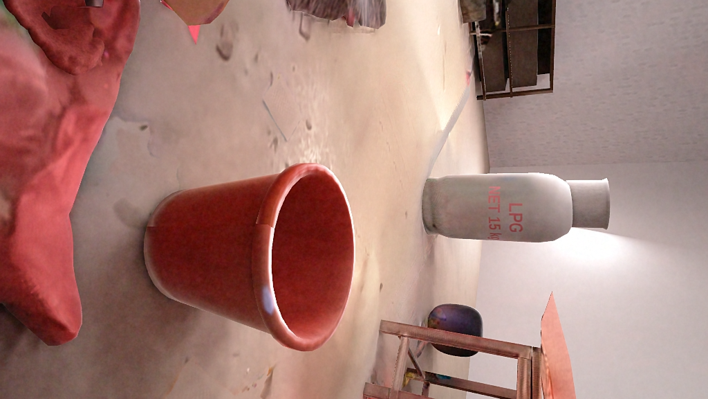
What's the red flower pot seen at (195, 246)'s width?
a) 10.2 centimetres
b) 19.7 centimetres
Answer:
b) 19.7 centimetres
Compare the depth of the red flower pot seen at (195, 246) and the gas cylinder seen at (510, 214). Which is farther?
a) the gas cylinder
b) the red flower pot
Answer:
a) the gas cylinder
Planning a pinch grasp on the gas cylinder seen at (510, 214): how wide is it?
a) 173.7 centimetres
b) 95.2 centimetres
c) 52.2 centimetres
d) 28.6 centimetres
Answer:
d) 28.6 centimetres
